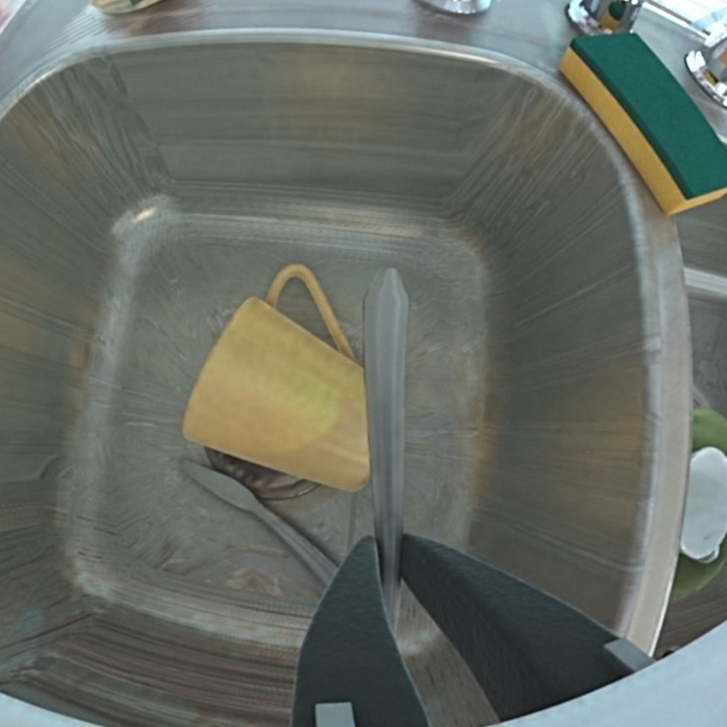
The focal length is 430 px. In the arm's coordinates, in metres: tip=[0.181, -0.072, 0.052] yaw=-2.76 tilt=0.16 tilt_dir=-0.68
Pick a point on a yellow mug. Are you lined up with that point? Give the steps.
Yellow mug: pixel (321, 422)
Going straight down, the gripper lands at: (360, 488)
Error right in the image ≈ -0.023 m
Error up in the image ≈ 0.044 m
Image right, in the arm's axes = (cos(yaw), sin(yaw)) = (cos(-2.76), sin(-2.76)) = (-0.928, -0.372)
Image up, in the arm's axes = (-sin(yaw), cos(yaw)) = (0.372, -0.928)
Move = error right × image right + error up × image up = -0.023 × (-0.928, -0.372) + 0.044 × (0.372, -0.928) = (0.038, -0.032) m
Goal = tip + move = (0.181, -0.072) + (0.038, -0.032) = (0.219, -0.104) m
Length of the move = √(0.038² + (-0.032)²) = 0.050 m
Lined up (within 0.02 m)? 0.050 ≥ 0.02, so no
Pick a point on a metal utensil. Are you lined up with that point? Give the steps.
Metal utensil: pixel (297, 540)
Going straight down, the gripper lands at: (360, 488)
Error right in the image ≈ -0.044 m
Error up in the image ≈ -0.048 m
Image right, in the arm's axes = (cos(yaw), sin(yaw)) = (cos(-2.76), sin(-2.76)) = (-0.928, -0.372)
Image up, in the arm's axes = (-sin(yaw), cos(yaw)) = (0.372, -0.928)
Move = error right × image right + error up × image up = -0.044 × (-0.928, -0.372) + (-0.048) × (0.372, -0.928) = (0.023, 0.061) m
Goal = tip + move = (0.181, -0.072) + (0.023, 0.061) = (0.204, -0.011) m
Length of the move = √(0.023² + 0.061²) = 0.065 m
Lined up (within 0.02 m)? 0.065 ≥ 0.02, so no
